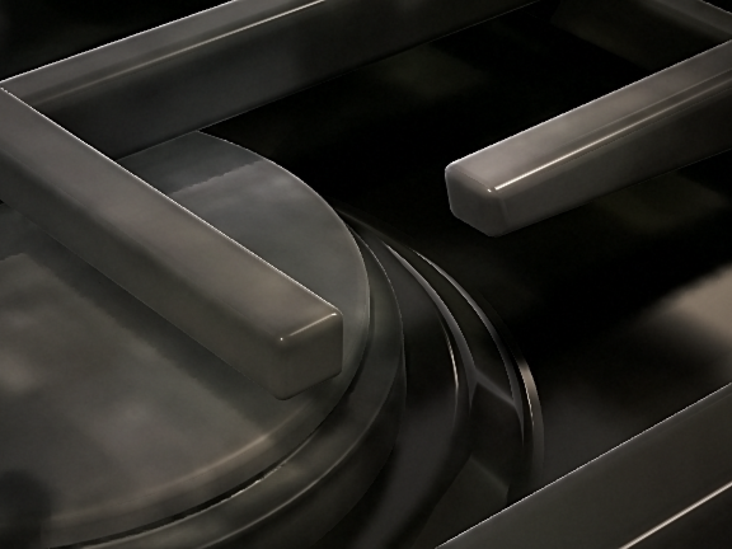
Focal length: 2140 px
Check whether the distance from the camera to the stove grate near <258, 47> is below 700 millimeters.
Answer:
Yes
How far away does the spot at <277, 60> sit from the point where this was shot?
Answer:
~332 millimeters
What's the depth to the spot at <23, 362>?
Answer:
~301 millimeters
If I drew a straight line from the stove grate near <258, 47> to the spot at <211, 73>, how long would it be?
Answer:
~9 millimeters
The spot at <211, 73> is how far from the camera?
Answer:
~325 millimeters
